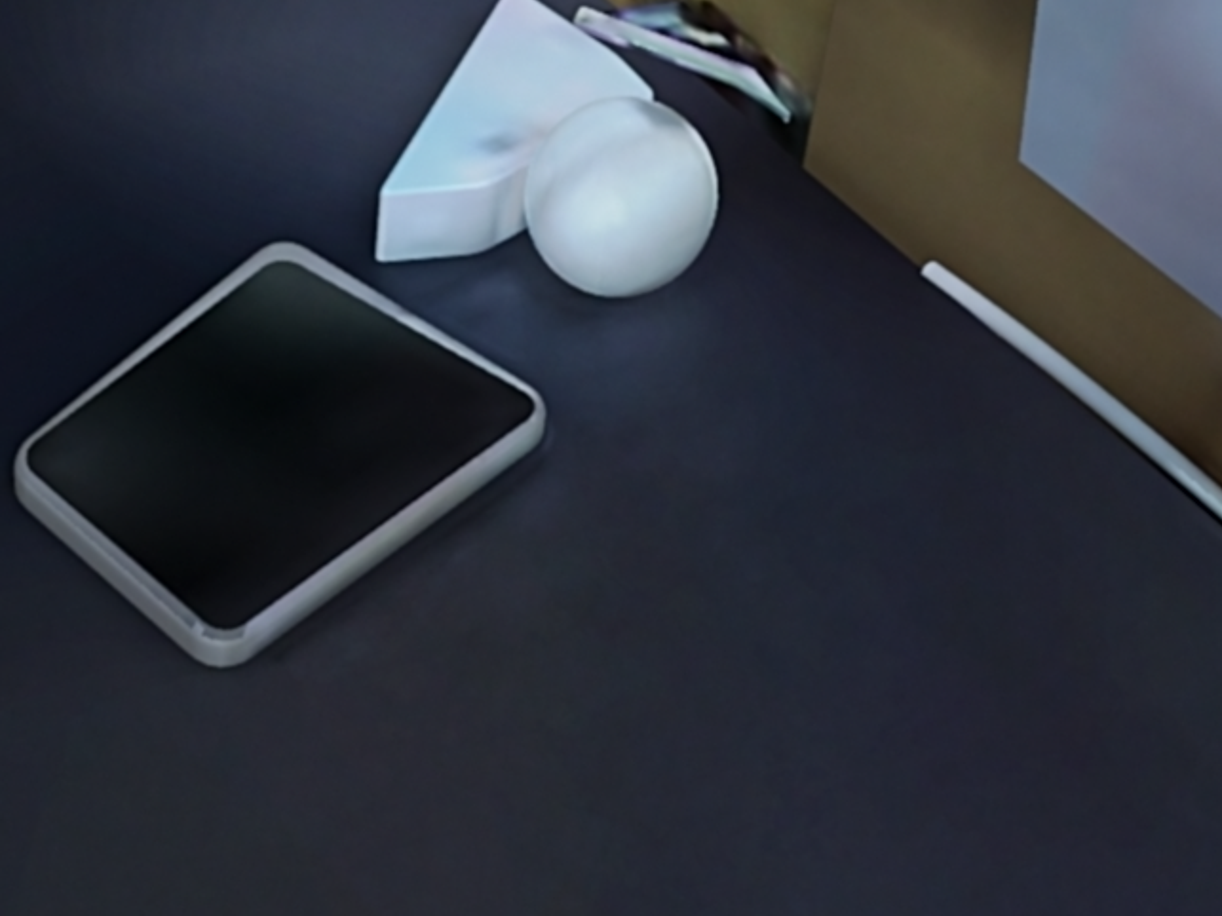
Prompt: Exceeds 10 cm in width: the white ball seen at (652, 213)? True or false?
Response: False.

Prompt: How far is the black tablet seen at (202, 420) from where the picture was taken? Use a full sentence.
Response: The camera sees the black tablet seen at (202, 420) at a depth of 87.0 cm.

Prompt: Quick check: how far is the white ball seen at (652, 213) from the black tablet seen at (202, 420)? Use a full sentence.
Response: The vector from the white ball seen at (652, 213) to the black tablet seen at (202, 420) has a length of 15.0 cm.

